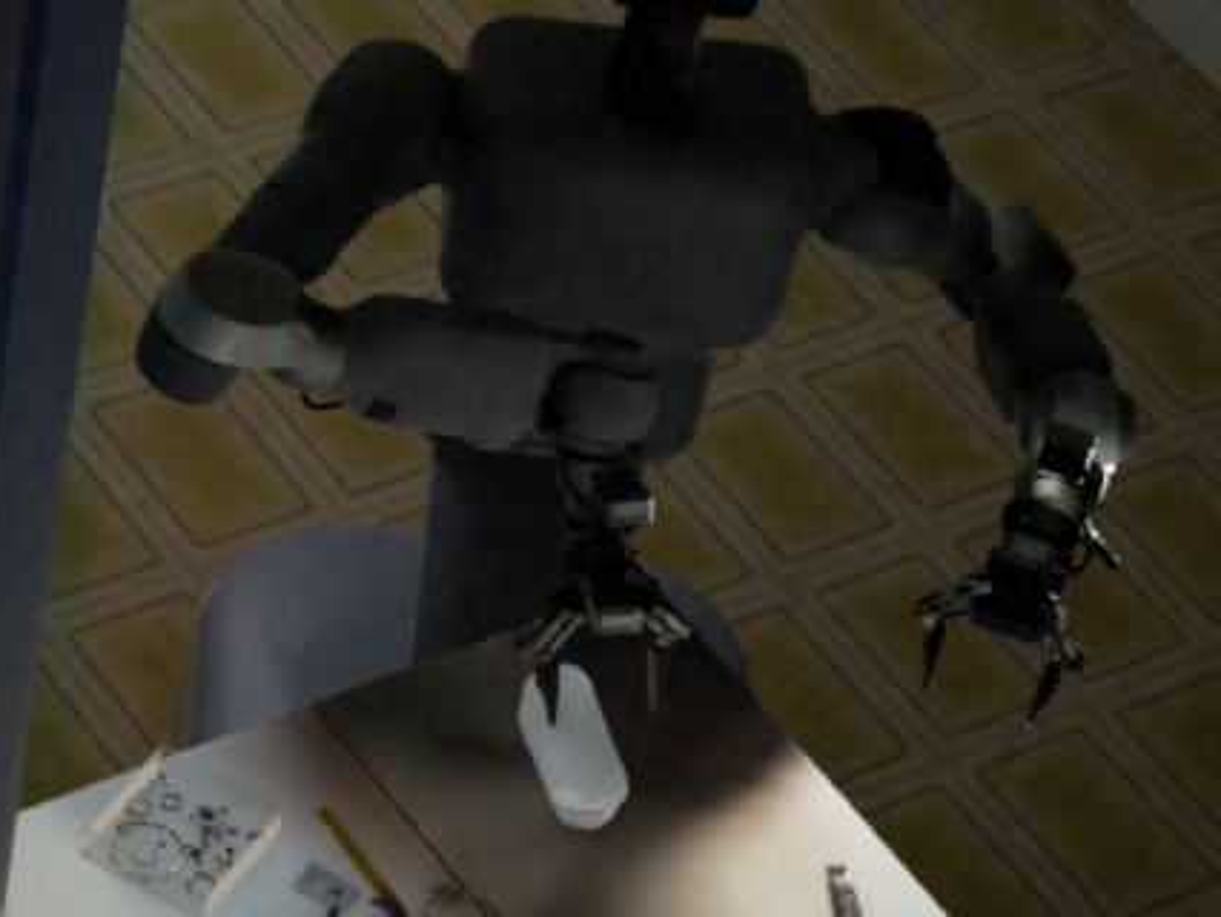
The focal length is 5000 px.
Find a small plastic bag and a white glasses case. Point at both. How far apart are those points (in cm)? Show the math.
Small plastic bag: pixel (310, 884), depth: about 418.2 cm
White glasses case: pixel (589, 792), depth: about 425.0 cm
Offset across the image: about 24.5 cm
Depth offset = 425.0 - 418.2 = 6.8 cm
Total distance = sqrt(offset across the image^2 + depth offset^2) = sqrt(24.5^2 + 6.8^2) = 25.4 cm
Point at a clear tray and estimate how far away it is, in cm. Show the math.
Location: (219, 795)
Edges: (114, 795), (249, 869)
Apparent span = sqrt((249 - 114)^2 + (869 - 795)^2) = 154 px
Physical span: about 12.9 cm
Distance = focal length * physical span / apparent span = 5000 * 12.9 / 154 = 418.8 cm
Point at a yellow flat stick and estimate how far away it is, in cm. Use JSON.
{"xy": [359, 861], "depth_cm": 420.7}
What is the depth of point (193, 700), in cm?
505.8
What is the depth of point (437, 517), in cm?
492.3
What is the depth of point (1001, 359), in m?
4.389
